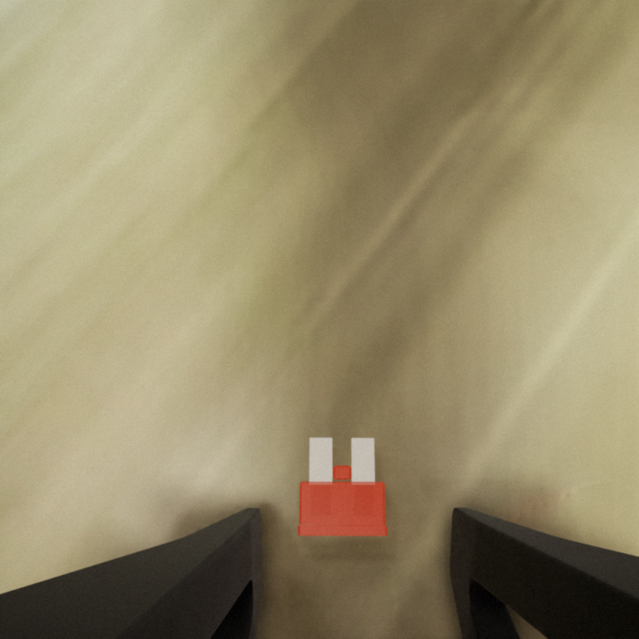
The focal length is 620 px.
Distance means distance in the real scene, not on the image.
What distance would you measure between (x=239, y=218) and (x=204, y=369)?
3.7cm

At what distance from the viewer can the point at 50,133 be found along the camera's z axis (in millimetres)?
151

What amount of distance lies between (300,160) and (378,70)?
1.27 inches

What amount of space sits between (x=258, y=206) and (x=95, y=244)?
0.039 meters

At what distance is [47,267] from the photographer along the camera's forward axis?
0.142m

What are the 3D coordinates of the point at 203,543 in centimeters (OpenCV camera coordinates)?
(-1.5, 2.9, 8.0)

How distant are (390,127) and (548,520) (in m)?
0.097

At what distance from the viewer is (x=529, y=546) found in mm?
78

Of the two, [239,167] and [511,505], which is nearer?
[511,505]

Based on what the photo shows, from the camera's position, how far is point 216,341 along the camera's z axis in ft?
0.452

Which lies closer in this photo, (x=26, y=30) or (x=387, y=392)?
(x=387, y=392)

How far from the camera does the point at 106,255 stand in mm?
143

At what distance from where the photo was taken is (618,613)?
0.187 ft

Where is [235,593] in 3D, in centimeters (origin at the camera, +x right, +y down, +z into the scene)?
(-1.2, 3.9, 8.8)

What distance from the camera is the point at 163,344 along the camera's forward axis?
137 mm

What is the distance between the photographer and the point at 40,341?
0.450 ft
